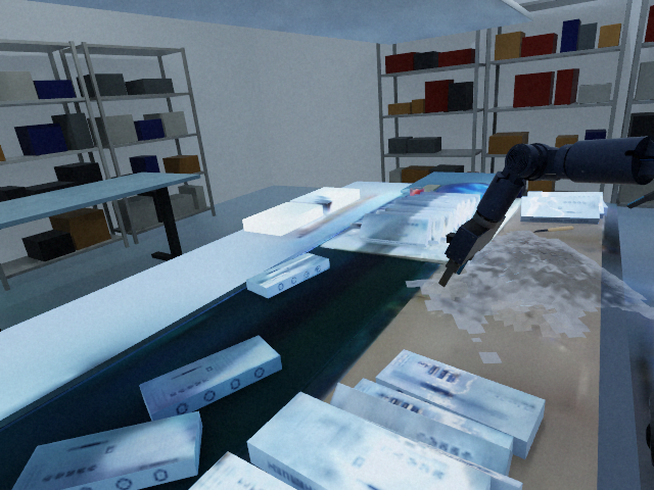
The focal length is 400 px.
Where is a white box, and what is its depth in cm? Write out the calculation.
Pixel: (180, 400)
Endpoints: (146, 406), (276, 352)
Span in the image = √((276 − 146)² + (406 − 352)²) = 141 px
Physical span ≈ 22.1 cm
Distance = focal length × physical span / span in the image = 400 × 22.1 / 141 = 62.7 cm
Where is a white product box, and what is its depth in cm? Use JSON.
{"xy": [561, 206], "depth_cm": 130.7}
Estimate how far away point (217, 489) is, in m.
0.369
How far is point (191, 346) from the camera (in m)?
0.819
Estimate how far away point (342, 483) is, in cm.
36.3
